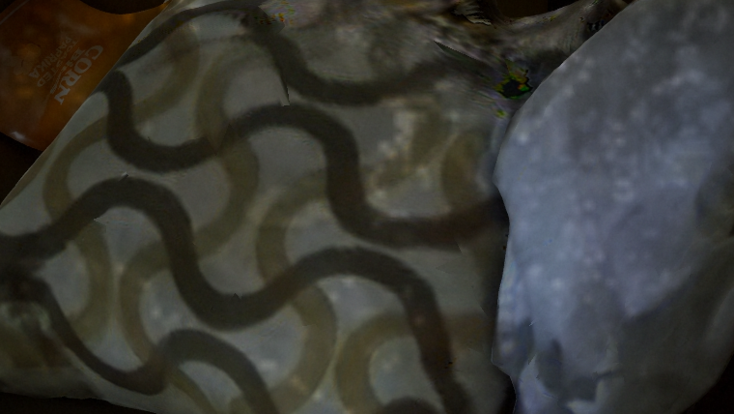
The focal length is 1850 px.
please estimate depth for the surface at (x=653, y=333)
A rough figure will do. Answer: 109 cm
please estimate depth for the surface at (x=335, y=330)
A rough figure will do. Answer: 115 cm
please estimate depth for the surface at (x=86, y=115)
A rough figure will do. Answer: 133 cm
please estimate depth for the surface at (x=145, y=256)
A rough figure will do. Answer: 124 cm
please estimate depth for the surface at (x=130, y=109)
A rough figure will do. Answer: 130 cm
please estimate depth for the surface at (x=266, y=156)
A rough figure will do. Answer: 123 cm
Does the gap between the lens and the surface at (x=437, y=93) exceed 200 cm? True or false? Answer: false
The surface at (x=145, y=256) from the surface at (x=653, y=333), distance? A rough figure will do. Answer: 35 cm
